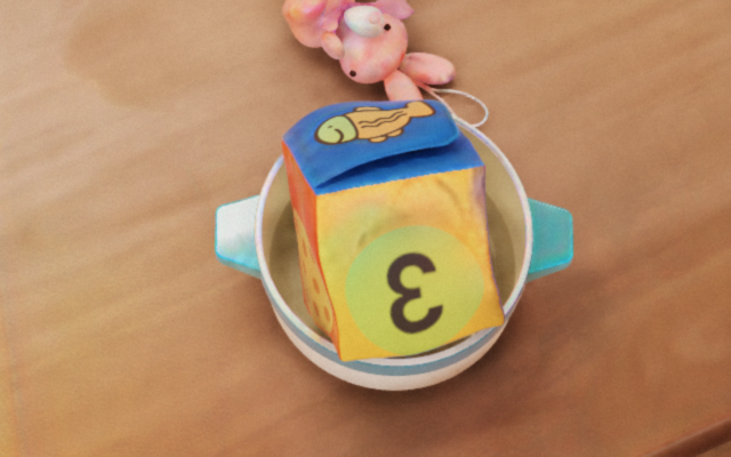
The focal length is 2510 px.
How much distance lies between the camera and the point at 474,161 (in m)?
1.069

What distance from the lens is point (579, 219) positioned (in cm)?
118.3

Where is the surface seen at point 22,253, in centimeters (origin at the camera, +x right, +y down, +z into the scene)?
(-16.0, 1.1, 117.6)

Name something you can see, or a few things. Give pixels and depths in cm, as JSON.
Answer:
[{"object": "multicoloured soft cube", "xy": [432, 267], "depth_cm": 107.3}, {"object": "pink plush toy", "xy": [370, 35], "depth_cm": 117.9}]

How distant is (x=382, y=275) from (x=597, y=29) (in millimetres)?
214

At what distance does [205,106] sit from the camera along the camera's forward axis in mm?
1200

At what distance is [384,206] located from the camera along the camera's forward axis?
41.72 inches

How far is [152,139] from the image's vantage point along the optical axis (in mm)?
1195

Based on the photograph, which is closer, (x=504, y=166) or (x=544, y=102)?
(x=504, y=166)

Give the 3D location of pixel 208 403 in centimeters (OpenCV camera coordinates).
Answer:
(-7.2, 8.0, 115.3)

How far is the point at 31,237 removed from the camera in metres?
1.178

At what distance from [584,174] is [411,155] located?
14.3 centimetres

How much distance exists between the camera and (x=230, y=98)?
120.2cm

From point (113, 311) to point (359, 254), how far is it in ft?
0.513

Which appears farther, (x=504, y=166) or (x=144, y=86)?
(x=144, y=86)

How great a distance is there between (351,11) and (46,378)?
8.76 inches

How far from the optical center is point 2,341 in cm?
116.2
